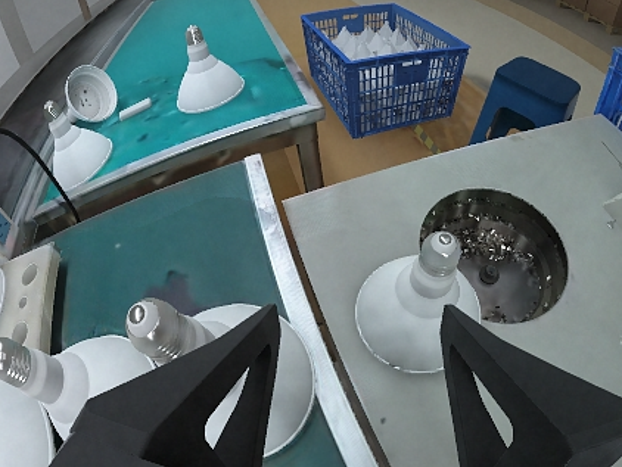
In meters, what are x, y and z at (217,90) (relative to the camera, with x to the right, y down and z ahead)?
(-0.150, -0.214, 0.469)

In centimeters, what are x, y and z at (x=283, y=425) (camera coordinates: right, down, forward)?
(-2.1, 12.0, 18.7)

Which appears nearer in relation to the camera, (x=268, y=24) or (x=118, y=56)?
(x=268, y=24)

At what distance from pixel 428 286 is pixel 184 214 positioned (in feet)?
0.803

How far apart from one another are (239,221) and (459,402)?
0.854 feet

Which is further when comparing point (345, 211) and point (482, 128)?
point (482, 128)

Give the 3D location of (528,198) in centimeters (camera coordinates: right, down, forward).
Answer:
(27.1, -4.3, 35.4)

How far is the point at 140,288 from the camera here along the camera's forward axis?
11.16 inches

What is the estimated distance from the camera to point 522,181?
1.216 feet

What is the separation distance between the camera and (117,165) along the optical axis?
43.2 centimetres

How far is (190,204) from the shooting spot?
0.337 m

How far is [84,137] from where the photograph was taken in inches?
16.47

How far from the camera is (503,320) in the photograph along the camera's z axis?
347 millimetres

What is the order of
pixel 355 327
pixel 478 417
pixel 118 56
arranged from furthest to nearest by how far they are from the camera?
pixel 118 56 → pixel 355 327 → pixel 478 417

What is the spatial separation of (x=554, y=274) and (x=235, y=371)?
0.419 meters

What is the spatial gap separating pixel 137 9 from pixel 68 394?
1.634m

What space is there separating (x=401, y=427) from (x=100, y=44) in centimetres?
134.6

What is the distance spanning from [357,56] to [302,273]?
1177 millimetres

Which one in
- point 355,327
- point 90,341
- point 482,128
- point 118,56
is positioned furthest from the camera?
point 482,128

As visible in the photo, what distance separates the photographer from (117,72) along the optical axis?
27.07 inches

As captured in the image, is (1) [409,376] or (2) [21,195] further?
(2) [21,195]

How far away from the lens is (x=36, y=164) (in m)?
0.455

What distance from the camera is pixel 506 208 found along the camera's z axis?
39.8 centimetres
